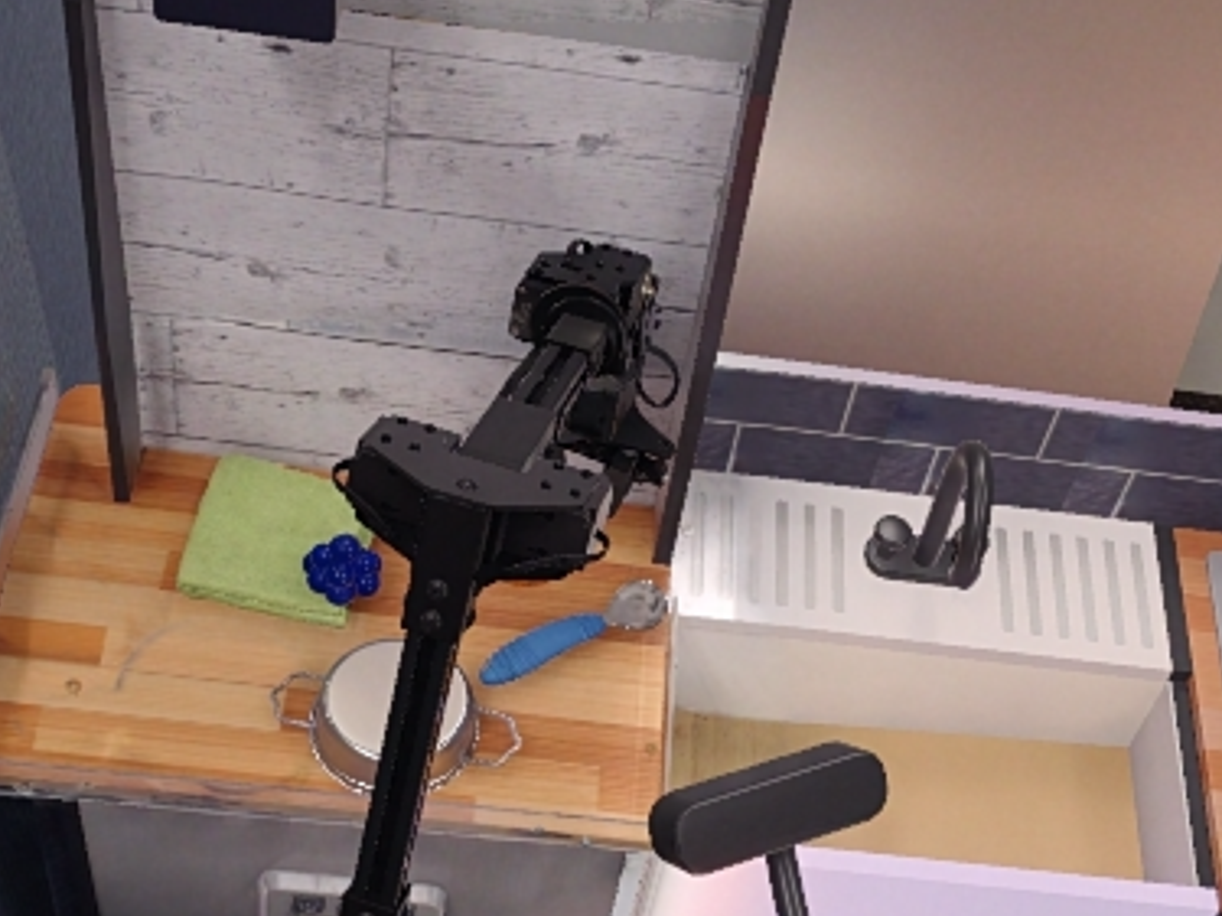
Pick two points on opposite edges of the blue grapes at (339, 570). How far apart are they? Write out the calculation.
Real span: about 4.6 cm
Edges: (306, 583), (380, 556)
Span in the image = sqrt((380 - 306)^2 + (583 - 556)^2) = 79 px
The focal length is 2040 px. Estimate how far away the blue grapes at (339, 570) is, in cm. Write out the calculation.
Distance from the camera = focal length * real span / span in the image = 2040 * 4.6 / 79 = 118.8 cm
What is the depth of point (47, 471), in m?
1.245
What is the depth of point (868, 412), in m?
1.270
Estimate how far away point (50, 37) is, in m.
1.358
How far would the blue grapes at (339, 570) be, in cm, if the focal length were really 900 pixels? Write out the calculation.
Distance from the camera = focal length * real span / span in the image = 900 * 4.6 / 79 = 52.4 cm
